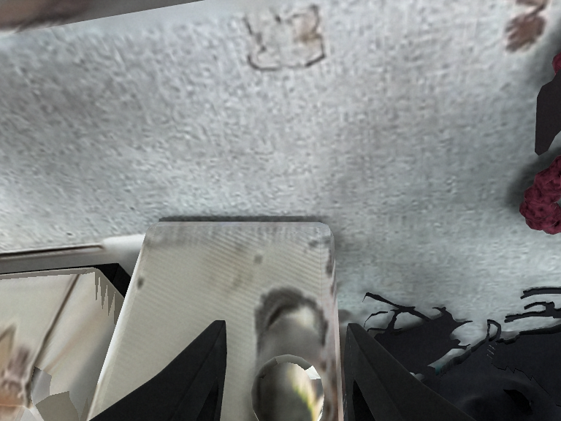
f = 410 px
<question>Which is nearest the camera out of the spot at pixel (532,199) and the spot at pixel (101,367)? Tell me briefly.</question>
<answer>It's the spot at pixel (532,199).</answer>
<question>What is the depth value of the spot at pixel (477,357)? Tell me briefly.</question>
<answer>250 mm from the camera.</answer>
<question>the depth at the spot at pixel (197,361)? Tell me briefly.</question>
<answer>I'd estimate 83 mm.</answer>
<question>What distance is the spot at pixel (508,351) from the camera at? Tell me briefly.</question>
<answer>Depth: 244 mm.</answer>
